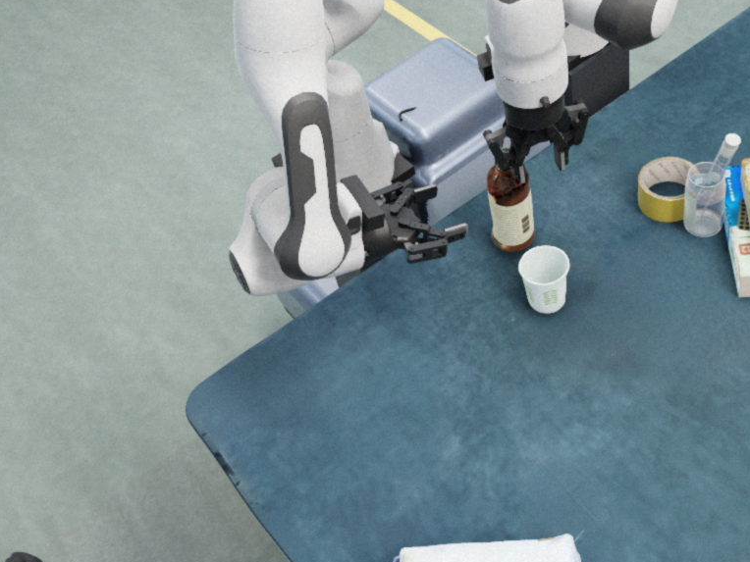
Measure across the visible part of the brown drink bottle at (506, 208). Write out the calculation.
Actual size ≈ 6.1 cm
Opposite edges: (490, 210), (531, 206)
Size in pixels = √((531 − 490)² + (210 − 206)²) = 41 px
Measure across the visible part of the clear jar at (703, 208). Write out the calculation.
Actual size ≈ 11.9 cm
Opposite edges: (701, 237), (707, 161)
Size in pixels = √((707 − 701)² + (237 − 161)²) = 76 px
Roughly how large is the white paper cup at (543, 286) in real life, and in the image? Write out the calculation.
Actual size ≈ 10.2 cm
Opposite edges: (543, 245), (543, 312)
Size in pixels = 312 − 245 = 67 px
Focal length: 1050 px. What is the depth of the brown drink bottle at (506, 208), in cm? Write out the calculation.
Distance from the camera = focal length × actual size ÷ size in pixels = 1050 × 6.1 ÷ 41 = 156.2 cm
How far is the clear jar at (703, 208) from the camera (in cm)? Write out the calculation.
Distance from the camera = focal length × actual size ÷ size in pixels = 1050 × 11.9 ÷ 76 = 164.4 cm
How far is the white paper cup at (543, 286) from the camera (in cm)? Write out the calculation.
Distance from the camera = focal length × actual size ÷ size in pixels = 1050 × 10.2 ÷ 67 = 159.9 cm
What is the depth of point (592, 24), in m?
1.20
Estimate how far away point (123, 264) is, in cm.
286.7
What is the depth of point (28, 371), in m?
2.69
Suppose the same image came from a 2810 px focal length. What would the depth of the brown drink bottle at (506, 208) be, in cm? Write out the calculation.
Distance from the camera = focal length × actual size ÷ size in pixels = 2810 × 6.1 ÷ 41 = 418.1 cm
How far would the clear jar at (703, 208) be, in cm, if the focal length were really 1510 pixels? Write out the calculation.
Distance from the camera = focal length × actual size ÷ size in pixels = 1510 × 11.9 ÷ 76 = 236.4 cm
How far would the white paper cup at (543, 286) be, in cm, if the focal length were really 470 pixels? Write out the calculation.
Distance from the camera = focal length × actual size ÷ size in pixels = 470 × 10.2 ÷ 67 = 71.6 cm
